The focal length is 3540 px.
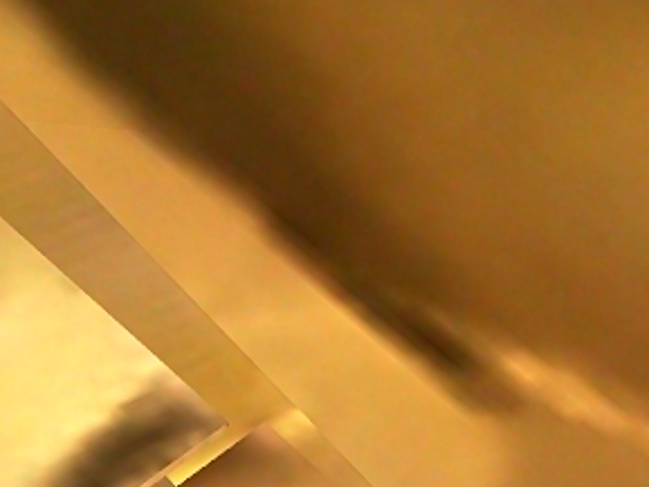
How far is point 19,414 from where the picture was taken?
841 mm

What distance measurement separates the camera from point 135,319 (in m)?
1.73

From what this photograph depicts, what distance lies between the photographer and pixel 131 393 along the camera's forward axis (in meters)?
0.85

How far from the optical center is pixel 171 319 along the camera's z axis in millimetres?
1737

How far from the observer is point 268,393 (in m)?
1.71

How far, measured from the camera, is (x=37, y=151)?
1.82 m

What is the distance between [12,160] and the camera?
1809mm

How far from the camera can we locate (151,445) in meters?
0.84

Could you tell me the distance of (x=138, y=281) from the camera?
1754mm
